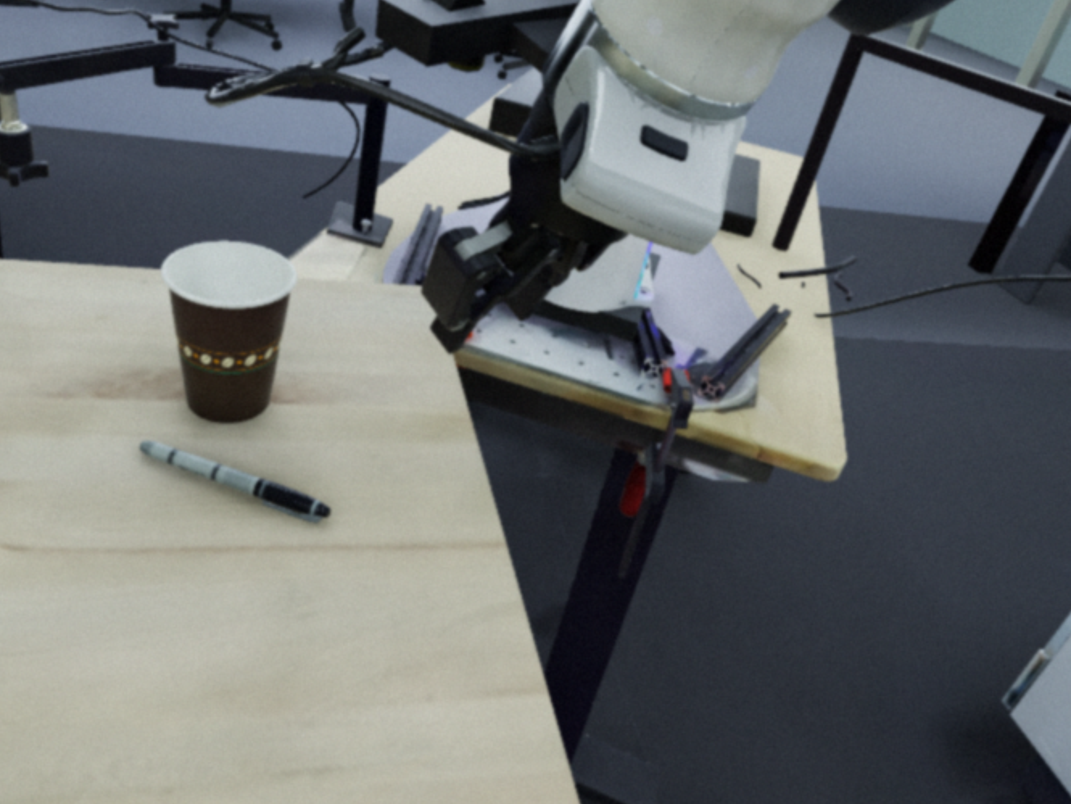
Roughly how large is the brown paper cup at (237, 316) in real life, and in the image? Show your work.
Physical size ≈ 12.7 cm
Edge pixels: (222, 241), (257, 415)
Size in pixels = √((257 - 222)² + (415 - 241)²) = 177 px
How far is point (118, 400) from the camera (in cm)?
61.2
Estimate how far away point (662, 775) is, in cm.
139.9
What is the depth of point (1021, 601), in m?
1.923
